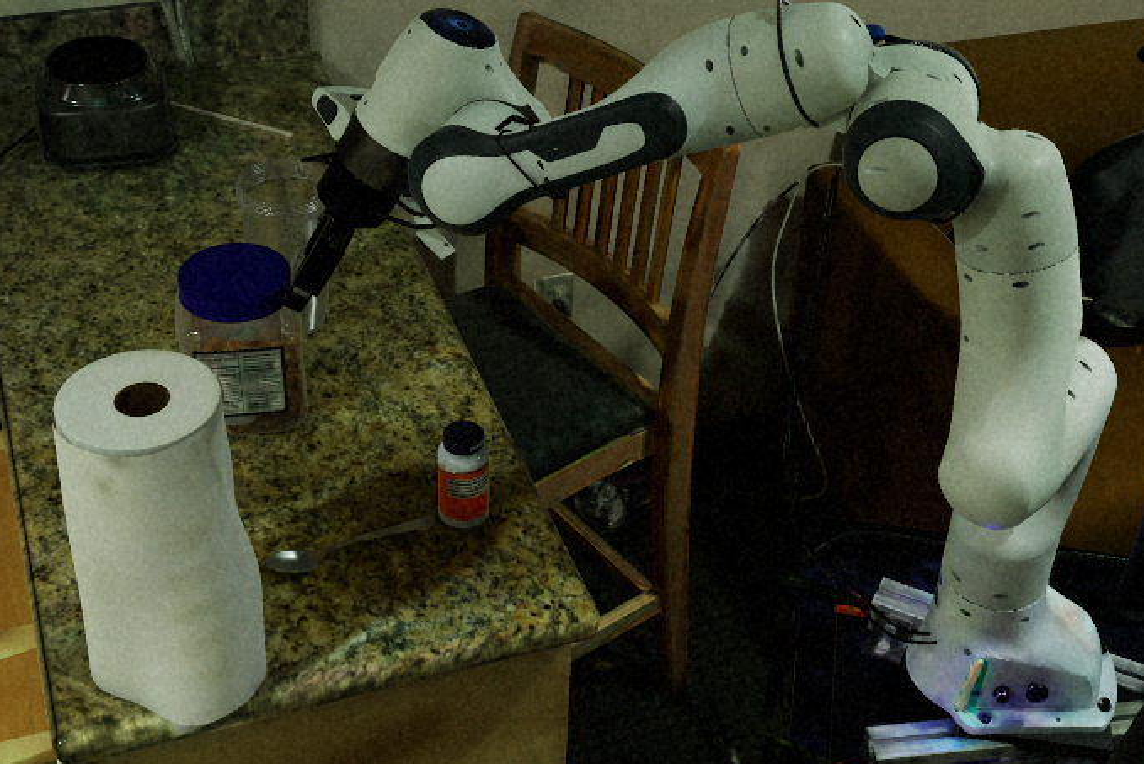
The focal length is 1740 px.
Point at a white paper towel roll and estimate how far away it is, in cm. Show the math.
Pixel: (142, 570)
Endpoints: (130, 350), (192, 724)
Span in the image = √((192 − 130)² + (724 − 350)²) = 379 px
Physical span ≈ 33.1 cm
Distance from the camera = focal length × physical span ÷ span in the image = 1740 × 33.1 ÷ 379 = 152.0 cm
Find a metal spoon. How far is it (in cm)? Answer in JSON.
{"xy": [299, 564], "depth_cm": 169.0}
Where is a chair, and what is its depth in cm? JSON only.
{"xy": [612, 420], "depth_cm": 247.2}
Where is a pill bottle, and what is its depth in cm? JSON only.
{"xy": [464, 486], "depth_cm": 171.7}
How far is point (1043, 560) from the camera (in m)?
1.716
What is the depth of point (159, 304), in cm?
201.3
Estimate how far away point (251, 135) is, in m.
2.329
